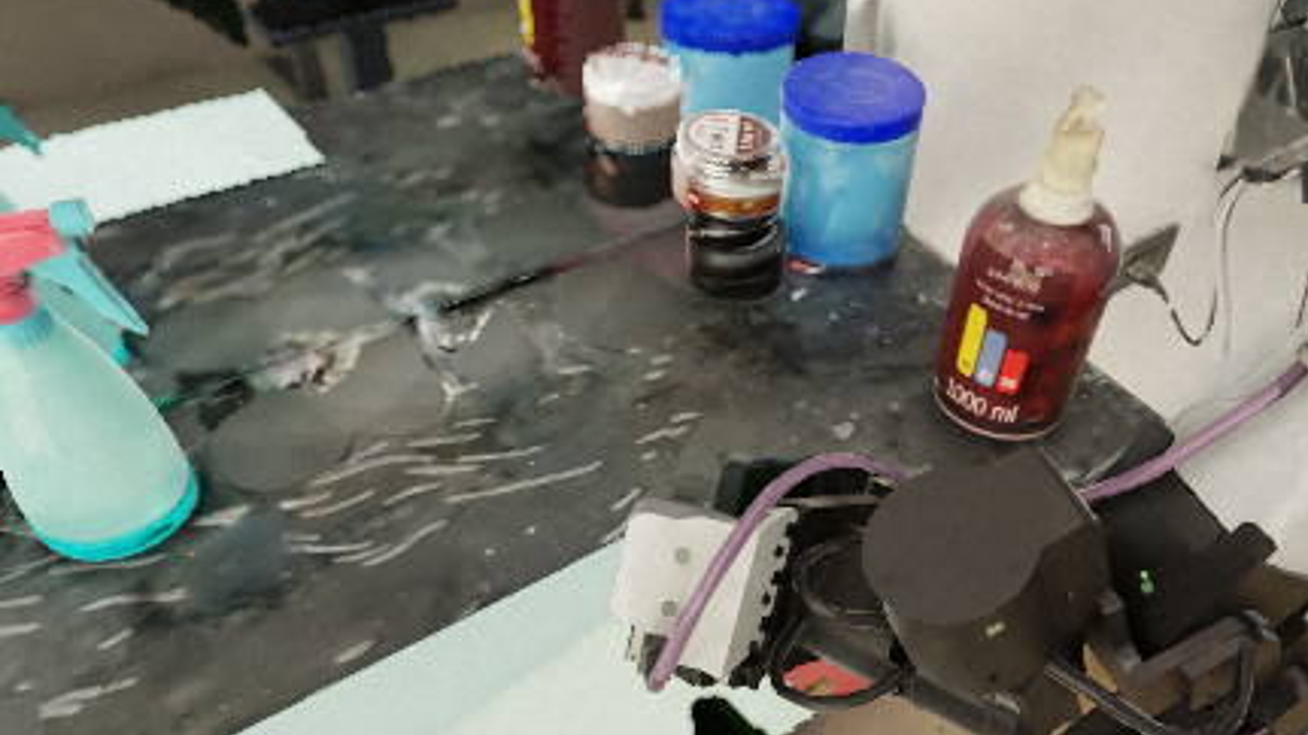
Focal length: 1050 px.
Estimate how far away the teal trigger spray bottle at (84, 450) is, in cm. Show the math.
Real span ≈ 14.3 cm
Edges: (9, 325), (143, 549)
Span in pixels = √((143 - 9)² + (549 - 325)²) = 261 px
Distance = focal length · real span / span in pixels = 1050 · 14.3 / 261 = 57.5 cm
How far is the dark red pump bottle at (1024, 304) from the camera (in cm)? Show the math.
Real span ≈ 23.1 cm
Edges: (981, 433), (1097, 88)
Span in pixels = √((1097 - 981)² + (433 - 88)²) = 364 px
Distance = focal length · real span / span in pixels = 1050 · 23.1 / 364 = 66.6 cm
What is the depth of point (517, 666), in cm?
57.5
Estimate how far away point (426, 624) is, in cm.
59.3
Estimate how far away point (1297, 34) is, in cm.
127.4
